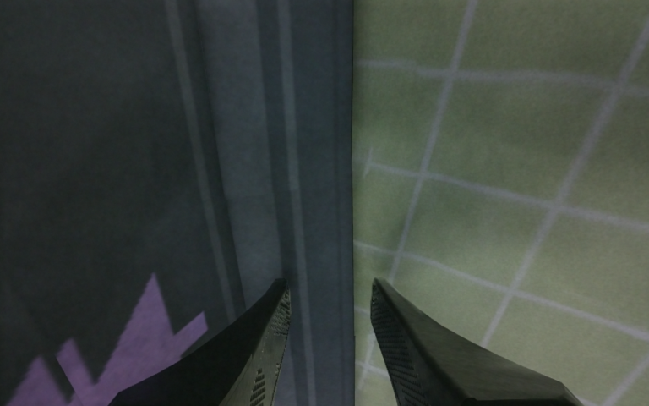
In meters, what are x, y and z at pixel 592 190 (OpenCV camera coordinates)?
(0.092, -0.004, 0.085)

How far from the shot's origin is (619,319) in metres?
0.09

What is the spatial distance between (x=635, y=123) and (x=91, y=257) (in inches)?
6.31

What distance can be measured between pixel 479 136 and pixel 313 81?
0.217ft

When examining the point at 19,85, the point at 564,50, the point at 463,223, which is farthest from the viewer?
the point at 463,223

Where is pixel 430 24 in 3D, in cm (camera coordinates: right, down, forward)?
(3.8, -6.4, 8.9)

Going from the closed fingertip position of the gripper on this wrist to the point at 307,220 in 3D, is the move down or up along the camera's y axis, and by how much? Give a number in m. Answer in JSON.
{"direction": "up", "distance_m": 0.034}

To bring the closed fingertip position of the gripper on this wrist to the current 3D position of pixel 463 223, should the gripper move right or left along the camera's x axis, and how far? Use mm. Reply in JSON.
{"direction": "right", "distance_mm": 55}

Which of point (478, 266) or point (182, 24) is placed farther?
point (478, 266)

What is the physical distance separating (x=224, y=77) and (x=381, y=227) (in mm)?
90

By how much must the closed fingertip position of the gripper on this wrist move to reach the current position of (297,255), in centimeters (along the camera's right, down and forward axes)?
(-1.6, -1.7, 0.4)

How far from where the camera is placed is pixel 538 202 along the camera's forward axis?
3.60 inches

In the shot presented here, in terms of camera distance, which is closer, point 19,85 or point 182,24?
point 19,85

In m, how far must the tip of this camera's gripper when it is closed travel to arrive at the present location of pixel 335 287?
0.01

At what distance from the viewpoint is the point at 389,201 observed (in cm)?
11.3

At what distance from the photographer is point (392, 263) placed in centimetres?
12.1

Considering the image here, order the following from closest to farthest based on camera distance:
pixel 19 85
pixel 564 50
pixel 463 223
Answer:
1. pixel 19 85
2. pixel 564 50
3. pixel 463 223

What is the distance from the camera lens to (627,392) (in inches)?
3.88

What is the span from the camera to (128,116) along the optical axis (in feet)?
0.22

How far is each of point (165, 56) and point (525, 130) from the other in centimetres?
12.1

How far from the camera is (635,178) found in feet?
0.26

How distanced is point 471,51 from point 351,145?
0.174ft

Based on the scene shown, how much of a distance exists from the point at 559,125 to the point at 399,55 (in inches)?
2.36

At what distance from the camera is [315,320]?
5.12 inches

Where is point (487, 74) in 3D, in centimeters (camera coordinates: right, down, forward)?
(5.7, -4.5, 8.7)

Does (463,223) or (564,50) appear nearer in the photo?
(564,50)

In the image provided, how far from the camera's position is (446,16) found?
0.284 feet
